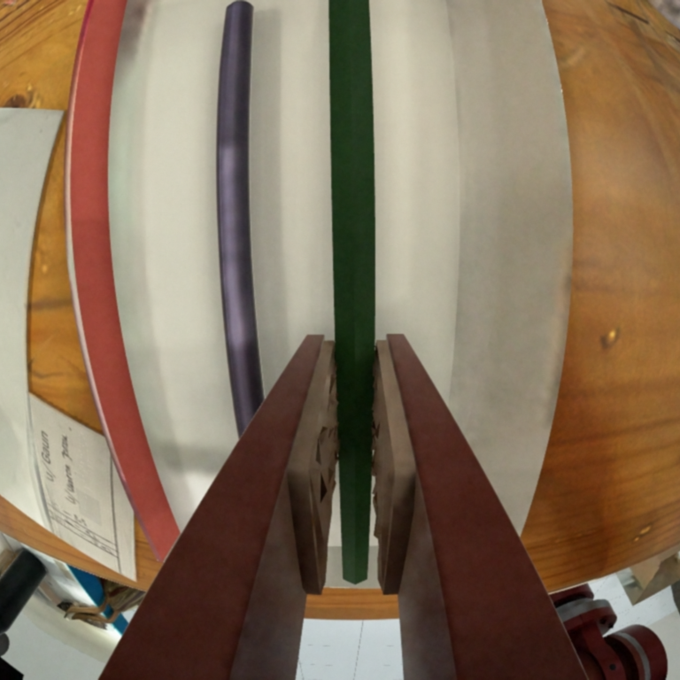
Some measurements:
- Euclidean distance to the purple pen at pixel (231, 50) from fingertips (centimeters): 7.6
